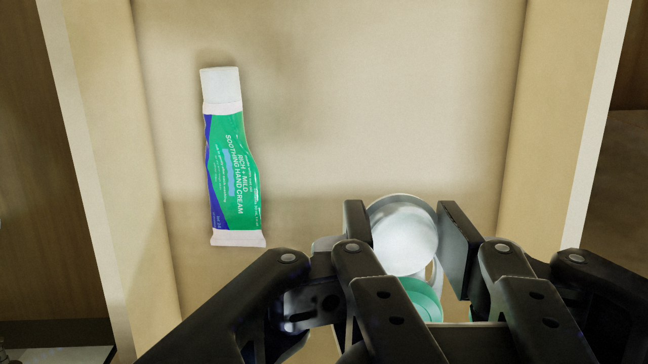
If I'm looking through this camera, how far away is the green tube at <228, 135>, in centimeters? 25.6 centimetres.
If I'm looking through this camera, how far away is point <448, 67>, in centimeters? 26.7 centimetres.
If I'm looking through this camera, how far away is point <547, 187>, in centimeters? 23.9 centimetres.
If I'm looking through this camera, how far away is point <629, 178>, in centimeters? 53.5 centimetres.
